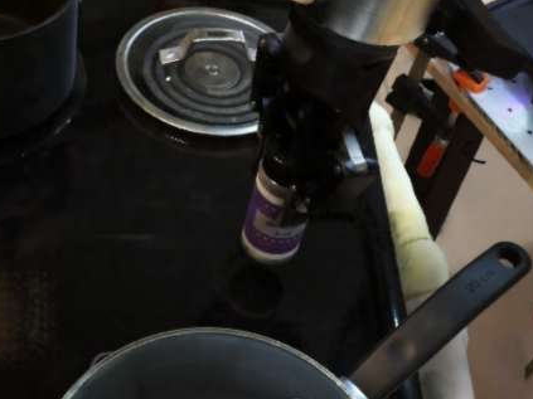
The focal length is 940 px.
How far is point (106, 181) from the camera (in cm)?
78.3
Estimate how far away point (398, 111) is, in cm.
128.3
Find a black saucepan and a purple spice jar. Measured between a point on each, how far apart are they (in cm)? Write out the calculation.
Black saucepan: at (391, 365), depth: about 60.1 cm
Purple spice jar: at (274, 248), depth: about 70.2 cm
Difference in the image plane: about 10.0 cm
Depth difference = 70.2 - 60.1 = 10.1 cm
Total distance = sqrt(difference in the image plane^2 + depth difference^2) = sqrt(10.0^2 + 10.1^2) = 14.2 cm
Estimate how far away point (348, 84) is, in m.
0.57
